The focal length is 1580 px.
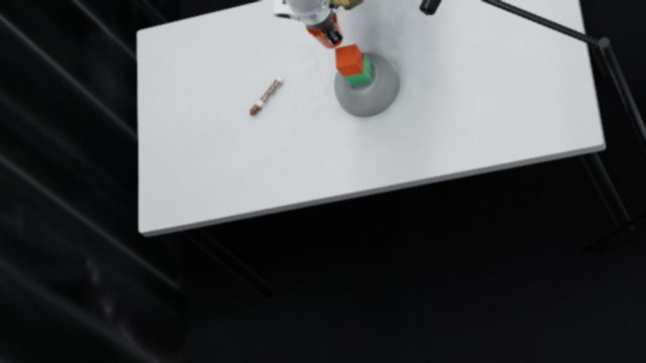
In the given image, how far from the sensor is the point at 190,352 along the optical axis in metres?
4.746

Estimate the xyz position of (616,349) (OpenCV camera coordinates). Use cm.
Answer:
(80.0, 45.9, 429.9)

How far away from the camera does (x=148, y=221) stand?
4.082m

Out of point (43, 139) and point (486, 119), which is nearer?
point (486, 119)

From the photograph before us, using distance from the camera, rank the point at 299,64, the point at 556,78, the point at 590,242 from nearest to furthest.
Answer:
the point at 556,78 < the point at 299,64 < the point at 590,242

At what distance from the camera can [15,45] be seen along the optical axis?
4.031m

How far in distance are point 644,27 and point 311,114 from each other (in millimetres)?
1173

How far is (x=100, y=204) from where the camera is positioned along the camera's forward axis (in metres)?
4.402

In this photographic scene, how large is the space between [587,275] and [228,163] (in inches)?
42.77

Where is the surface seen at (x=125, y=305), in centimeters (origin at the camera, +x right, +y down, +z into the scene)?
(-55.4, 34.7, 442.0)

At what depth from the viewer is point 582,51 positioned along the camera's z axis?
12.576ft

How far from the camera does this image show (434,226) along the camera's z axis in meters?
4.622

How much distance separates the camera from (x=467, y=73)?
154.36 inches

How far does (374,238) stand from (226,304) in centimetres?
49.7

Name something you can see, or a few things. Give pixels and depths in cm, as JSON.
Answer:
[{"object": "green cube", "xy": [367, 76], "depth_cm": 389.8}, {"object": "orange-red cube", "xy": [346, 58], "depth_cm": 384.5}, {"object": "grey bowl", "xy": [352, 98], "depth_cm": 393.7}]

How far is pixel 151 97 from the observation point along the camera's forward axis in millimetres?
4224

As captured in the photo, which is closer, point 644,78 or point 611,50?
point 611,50

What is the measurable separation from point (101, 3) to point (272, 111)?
0.849 meters
